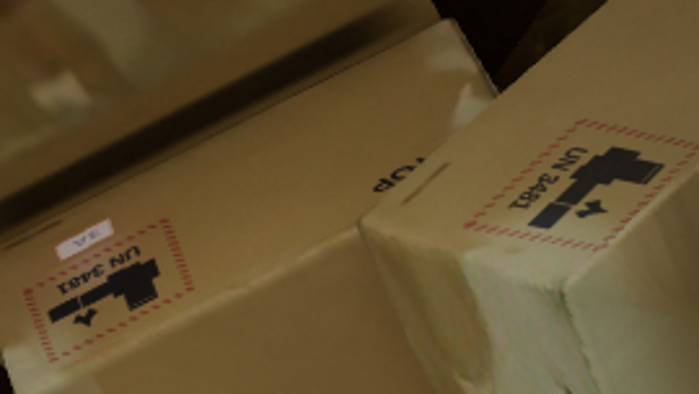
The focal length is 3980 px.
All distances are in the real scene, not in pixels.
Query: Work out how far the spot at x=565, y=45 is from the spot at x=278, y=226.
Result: Approx. 0.19 meters
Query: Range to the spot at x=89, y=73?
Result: Approx. 2.26 meters
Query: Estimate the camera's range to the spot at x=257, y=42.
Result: Approx. 2.28 meters
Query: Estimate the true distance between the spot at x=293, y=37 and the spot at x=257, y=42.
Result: Approx. 0.02 meters
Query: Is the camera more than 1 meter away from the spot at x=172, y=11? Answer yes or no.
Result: Yes
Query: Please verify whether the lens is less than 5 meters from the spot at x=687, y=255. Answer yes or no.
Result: Yes
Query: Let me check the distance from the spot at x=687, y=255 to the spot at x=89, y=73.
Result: Approx. 0.41 meters
